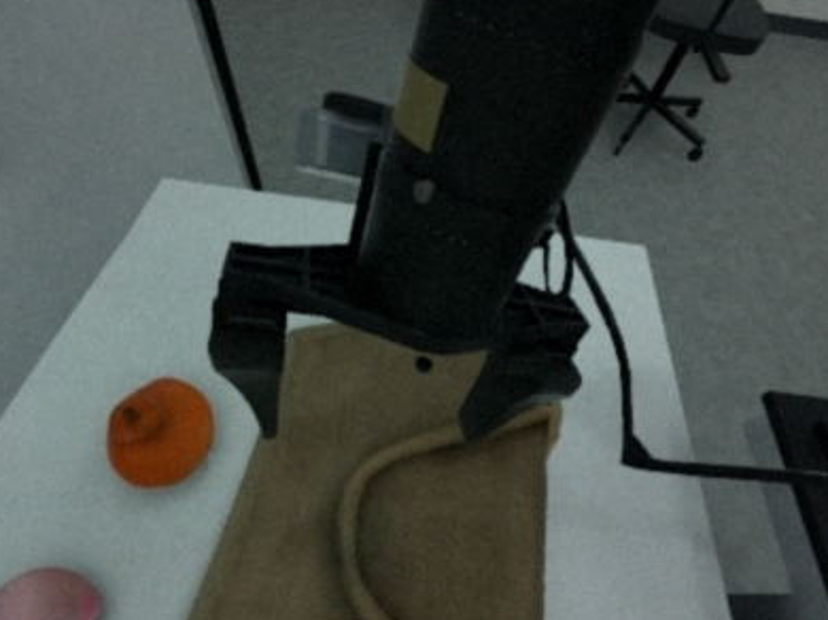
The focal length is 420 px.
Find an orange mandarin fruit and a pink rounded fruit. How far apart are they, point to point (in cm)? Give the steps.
Orange mandarin fruit: at (151, 449), depth ≈ 31.8 cm
Pink rounded fruit: at (52, 616), depth ≈ 26.9 cm
Gap in the image plane ≈ 10.3 cm
Depth gap = 31.8 − 26.9 = 4.9 cm
Total distance = √(gap in the image plane² + depth gap²) = √(10.3² + 4.9²) = 11.4 cm
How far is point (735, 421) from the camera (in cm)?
127.4
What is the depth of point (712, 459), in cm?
120.7
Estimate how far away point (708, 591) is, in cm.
34.9
